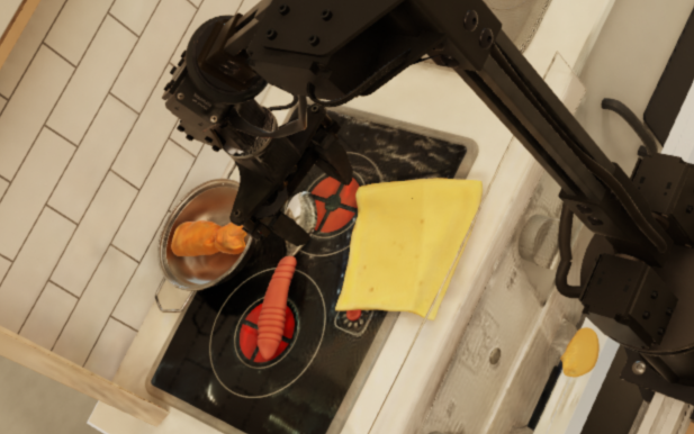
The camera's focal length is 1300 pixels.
Operator: For point (539,389) and point (73,410), which is farther from the camera?
A) point (539,389)
B) point (73,410)
Robot: B
Operator: For the spoon located at (275,309) and point (452,52), which is farther from the camera?
A) the spoon located at (275,309)
B) point (452,52)
Robot: A
Operator: For point (41,413) and the stove knob located at (544,236), which is farther from the camera?
A) the stove knob located at (544,236)
B) point (41,413)
Robot: B
